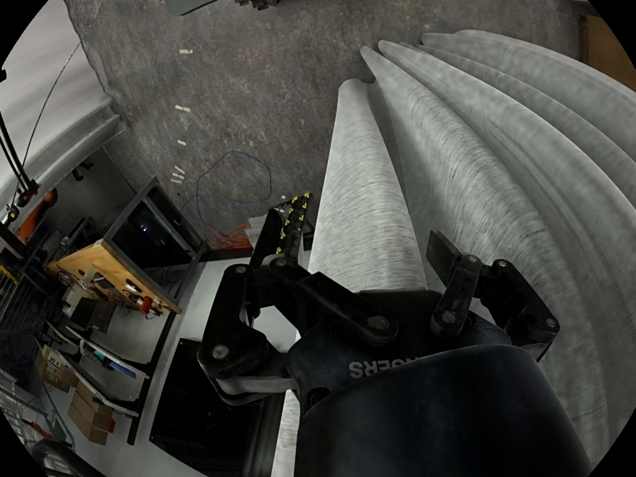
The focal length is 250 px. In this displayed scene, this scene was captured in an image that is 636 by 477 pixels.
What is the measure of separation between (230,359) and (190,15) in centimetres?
164.8

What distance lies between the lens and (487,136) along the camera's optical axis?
0.23 meters

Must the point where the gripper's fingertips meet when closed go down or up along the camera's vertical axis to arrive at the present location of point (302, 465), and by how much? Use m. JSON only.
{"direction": "down", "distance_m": 0.051}

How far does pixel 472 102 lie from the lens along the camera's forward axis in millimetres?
210

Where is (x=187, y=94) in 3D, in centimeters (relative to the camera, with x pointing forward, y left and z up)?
(123.0, 82.5, 91.1)

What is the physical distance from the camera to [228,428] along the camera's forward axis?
1064 millimetres

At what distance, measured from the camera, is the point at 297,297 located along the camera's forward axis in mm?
99

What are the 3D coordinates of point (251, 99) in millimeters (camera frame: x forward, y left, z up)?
(1247, 383, 808)

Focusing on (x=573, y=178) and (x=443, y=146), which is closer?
(x=573, y=178)

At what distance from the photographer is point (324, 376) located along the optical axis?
64 mm

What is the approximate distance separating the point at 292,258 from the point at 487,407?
10.7 centimetres

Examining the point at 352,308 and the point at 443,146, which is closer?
the point at 352,308

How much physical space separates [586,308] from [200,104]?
175.3 cm

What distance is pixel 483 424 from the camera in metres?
0.03

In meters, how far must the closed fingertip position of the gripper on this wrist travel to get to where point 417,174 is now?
0.29

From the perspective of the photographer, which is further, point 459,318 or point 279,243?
point 279,243

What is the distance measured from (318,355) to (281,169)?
63.66 inches

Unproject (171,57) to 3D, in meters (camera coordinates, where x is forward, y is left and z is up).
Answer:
(1.039, 0.895, 1.104)

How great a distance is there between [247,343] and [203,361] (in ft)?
0.06

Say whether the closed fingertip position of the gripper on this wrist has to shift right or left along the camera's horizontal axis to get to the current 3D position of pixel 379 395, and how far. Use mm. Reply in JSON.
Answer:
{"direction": "left", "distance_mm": 21}

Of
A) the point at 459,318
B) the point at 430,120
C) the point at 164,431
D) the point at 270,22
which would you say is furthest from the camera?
the point at 164,431

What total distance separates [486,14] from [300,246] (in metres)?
1.50

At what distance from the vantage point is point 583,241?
0.285 feet

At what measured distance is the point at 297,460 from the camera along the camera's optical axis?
41 mm

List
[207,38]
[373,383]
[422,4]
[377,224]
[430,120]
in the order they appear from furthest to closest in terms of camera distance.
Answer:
1. [207,38]
2. [422,4]
3. [430,120]
4. [377,224]
5. [373,383]

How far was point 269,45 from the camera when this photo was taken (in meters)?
1.00

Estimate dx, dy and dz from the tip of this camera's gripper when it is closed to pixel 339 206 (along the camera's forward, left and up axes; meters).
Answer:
(0.120, 0.007, 0.036)
